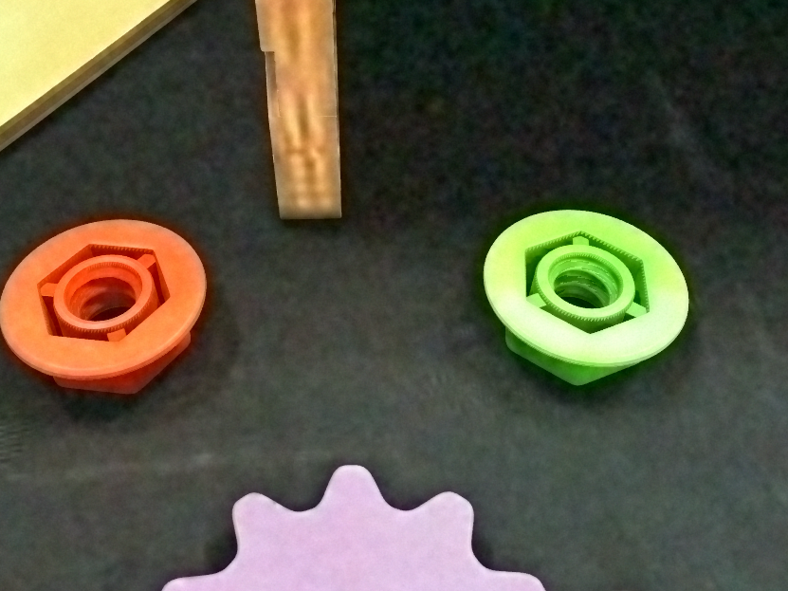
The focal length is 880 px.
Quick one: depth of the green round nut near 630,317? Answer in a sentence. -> The camera's distance to the green round nut near 630,317 comes out to 147mm.
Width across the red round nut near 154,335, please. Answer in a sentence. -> The breadth of the red round nut near 154,335 is about 34mm.
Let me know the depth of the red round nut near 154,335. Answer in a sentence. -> The distance from the camera to the red round nut near 154,335 is 142mm.
